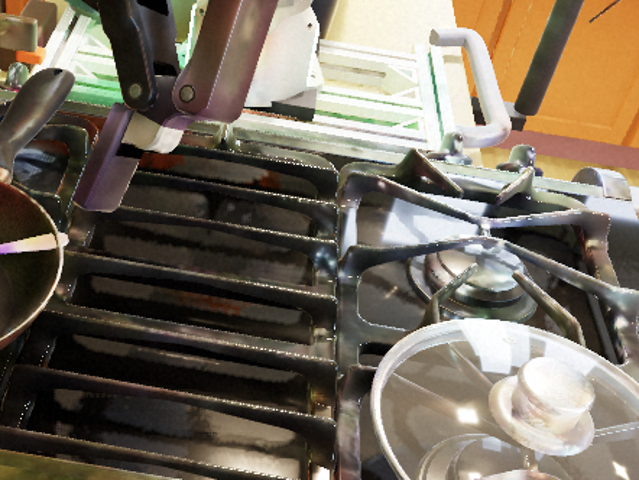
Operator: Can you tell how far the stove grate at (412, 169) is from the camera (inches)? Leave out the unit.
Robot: 32.6
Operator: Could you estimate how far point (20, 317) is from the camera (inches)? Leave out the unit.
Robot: 21.6
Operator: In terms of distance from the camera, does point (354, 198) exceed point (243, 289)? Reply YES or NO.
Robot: YES
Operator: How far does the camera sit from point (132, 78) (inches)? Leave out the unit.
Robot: 11.3
